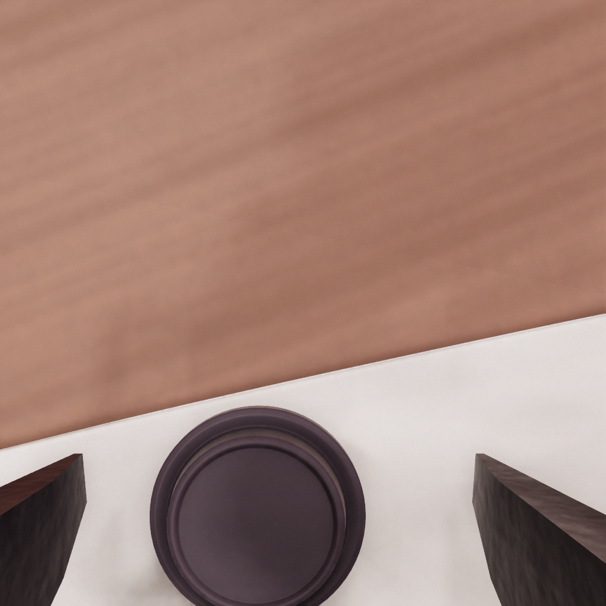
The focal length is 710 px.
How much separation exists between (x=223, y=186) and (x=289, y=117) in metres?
0.022

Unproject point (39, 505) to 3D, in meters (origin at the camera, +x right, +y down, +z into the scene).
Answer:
(-0.041, 0.031, 0.111)

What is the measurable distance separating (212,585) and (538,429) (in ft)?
0.270

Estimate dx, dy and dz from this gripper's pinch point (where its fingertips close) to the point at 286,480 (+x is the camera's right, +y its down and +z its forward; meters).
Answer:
(0.002, -0.005, -0.014)

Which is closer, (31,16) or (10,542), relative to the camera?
(10,542)

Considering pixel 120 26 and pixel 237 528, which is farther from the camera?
pixel 120 26

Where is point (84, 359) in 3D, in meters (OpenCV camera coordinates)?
(-0.050, 0.013, 0.163)

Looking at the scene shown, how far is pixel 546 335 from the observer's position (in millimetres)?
159

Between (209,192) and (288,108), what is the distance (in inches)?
1.05

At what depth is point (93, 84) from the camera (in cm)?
16.4

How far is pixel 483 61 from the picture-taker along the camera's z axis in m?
0.165

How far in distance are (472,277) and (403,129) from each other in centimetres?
3.8

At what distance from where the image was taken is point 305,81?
0.539 ft

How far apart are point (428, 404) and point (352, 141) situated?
0.062m

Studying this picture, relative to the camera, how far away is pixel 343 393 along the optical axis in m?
0.159

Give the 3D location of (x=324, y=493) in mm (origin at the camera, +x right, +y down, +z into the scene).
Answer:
(4, 32, 118)

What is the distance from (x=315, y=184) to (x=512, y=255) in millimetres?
48

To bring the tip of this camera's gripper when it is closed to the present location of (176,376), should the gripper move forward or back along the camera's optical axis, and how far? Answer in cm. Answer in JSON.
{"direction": "forward", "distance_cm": 3.1}

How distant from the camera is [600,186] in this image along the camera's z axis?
0.540ft

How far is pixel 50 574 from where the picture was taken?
0.115 metres

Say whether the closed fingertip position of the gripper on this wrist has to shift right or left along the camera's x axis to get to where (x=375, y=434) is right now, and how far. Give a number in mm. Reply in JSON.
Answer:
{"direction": "right", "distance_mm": 20}

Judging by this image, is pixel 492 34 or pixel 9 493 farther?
pixel 492 34

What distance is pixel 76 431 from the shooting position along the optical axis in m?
0.159

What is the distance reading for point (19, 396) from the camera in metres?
0.162

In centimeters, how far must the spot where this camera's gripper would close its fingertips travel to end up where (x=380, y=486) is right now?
3.5
